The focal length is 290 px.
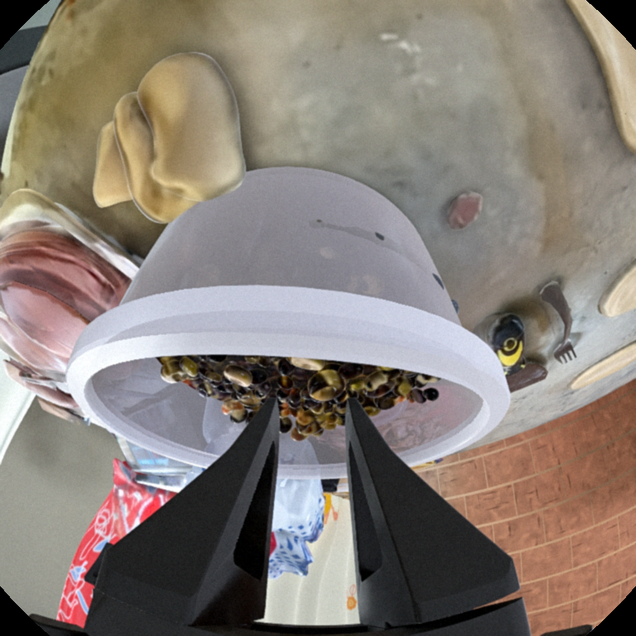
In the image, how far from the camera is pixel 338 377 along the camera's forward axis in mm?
128

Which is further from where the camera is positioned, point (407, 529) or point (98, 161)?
point (98, 161)

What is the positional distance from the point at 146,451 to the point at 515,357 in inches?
19.71

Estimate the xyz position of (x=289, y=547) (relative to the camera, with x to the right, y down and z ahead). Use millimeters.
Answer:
(-21, 169, 162)

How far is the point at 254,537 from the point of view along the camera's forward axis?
0.070m

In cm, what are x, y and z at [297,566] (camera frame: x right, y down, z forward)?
(-1.5, 19.0, 16.0)

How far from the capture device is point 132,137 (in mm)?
78

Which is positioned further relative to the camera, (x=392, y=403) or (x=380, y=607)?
(x=392, y=403)

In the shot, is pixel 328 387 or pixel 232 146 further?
pixel 328 387

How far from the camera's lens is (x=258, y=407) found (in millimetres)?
203

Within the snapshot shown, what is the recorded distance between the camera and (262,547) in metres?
0.068

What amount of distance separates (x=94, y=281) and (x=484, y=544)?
190mm

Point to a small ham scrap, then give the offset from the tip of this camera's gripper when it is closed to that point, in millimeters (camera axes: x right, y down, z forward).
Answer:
(464,206), offset (79, -91, 27)

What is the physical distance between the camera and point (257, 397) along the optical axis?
175 mm

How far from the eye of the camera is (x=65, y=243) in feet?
0.370

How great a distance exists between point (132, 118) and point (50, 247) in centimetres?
9.6

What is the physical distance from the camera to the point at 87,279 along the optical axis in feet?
0.407

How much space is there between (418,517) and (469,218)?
144 mm
